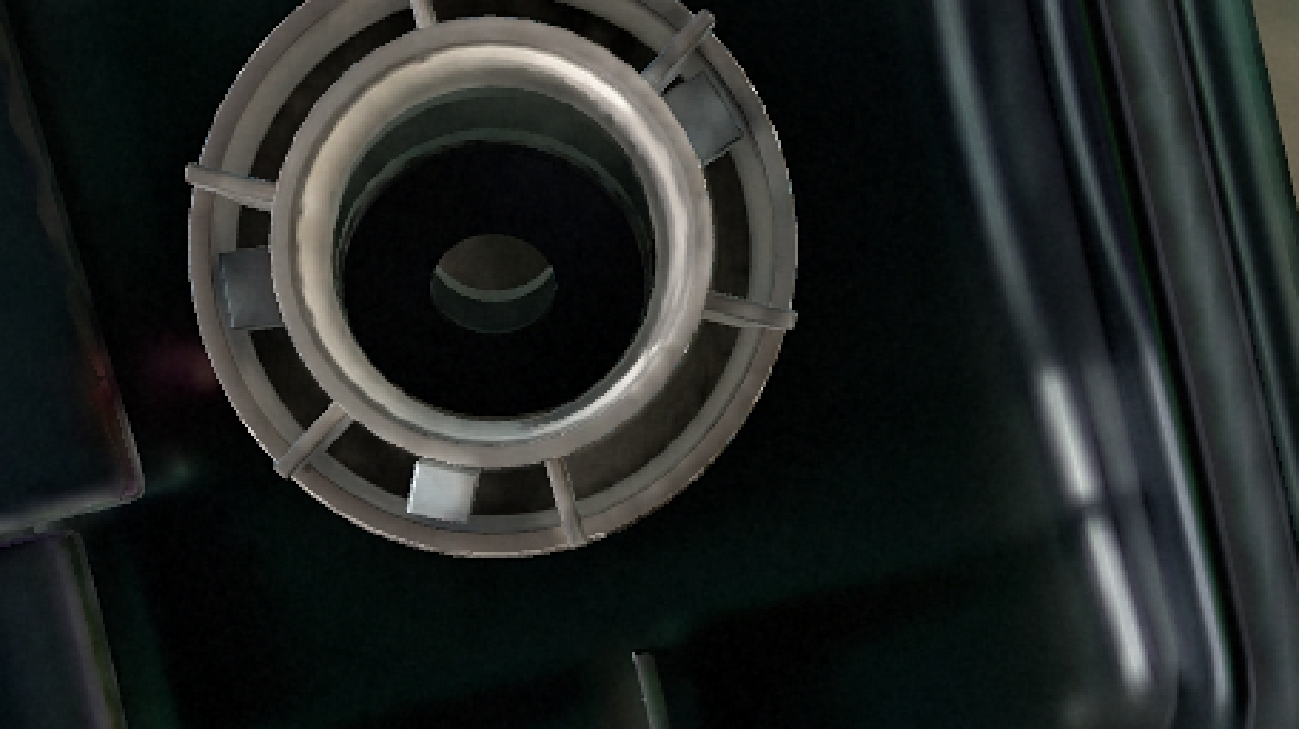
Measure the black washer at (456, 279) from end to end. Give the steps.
True span ≈ 2.4 cm
Edges: (341, 279), (643, 279)
Apparent span = 643 - 341 = 302 px
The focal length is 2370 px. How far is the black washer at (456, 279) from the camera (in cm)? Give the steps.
Depth = focal length * true span / apparent span = 2370 * 2.4 / 302 = 18.8 cm
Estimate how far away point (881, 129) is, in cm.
20.1
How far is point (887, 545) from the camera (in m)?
0.21
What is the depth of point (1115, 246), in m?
0.20
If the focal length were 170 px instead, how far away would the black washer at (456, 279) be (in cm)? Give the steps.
Depth = focal length * true span / apparent span = 170 * 2.4 / 302 = 1.4 cm
